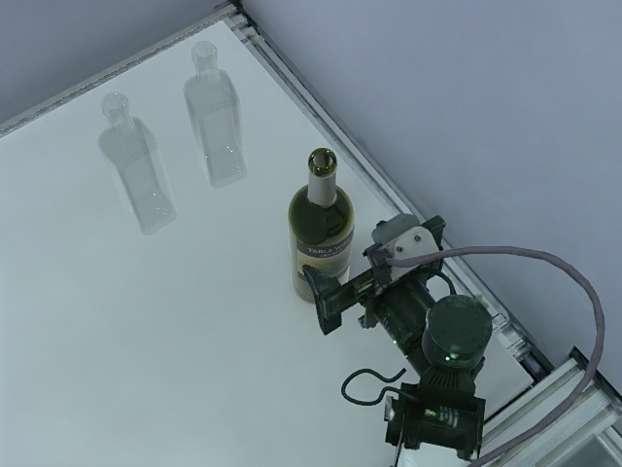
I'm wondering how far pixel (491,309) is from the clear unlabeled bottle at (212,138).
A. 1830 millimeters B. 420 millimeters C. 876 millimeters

B

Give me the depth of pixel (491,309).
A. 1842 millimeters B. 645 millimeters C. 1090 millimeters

C

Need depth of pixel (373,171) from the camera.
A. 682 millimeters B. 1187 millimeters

B

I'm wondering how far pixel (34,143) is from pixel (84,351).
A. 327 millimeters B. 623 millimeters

A

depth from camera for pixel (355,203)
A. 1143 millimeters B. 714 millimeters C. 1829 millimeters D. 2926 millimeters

A

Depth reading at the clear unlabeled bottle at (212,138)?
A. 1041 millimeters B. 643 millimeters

A

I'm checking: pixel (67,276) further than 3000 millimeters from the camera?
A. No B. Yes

A

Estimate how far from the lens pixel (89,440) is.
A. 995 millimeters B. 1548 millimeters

A

